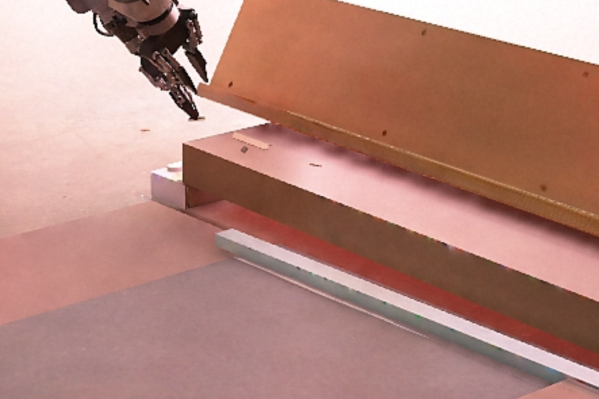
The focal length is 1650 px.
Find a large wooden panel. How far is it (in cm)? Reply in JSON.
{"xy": [317, 58], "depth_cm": 246.6}
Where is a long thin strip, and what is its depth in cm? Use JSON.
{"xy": [223, 240], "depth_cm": 224.0}
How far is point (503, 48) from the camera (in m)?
2.21
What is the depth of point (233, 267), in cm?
217.7
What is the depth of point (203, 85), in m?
2.60
